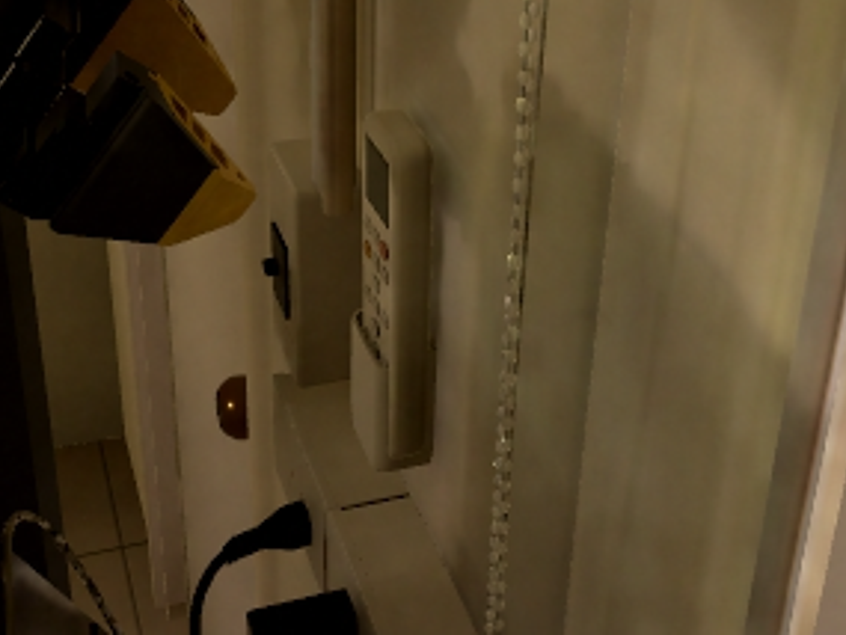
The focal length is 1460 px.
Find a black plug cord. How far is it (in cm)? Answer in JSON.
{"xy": [280, 535], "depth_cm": 76.5}
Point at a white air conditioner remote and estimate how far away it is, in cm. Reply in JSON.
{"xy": [399, 316], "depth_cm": 64.5}
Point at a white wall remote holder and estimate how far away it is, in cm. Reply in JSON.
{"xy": [375, 437], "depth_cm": 68.2}
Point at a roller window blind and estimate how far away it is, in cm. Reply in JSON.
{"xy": [515, 238], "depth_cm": 38.9}
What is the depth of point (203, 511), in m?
1.98
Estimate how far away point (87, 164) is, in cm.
49.6
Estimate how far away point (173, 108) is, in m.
0.50
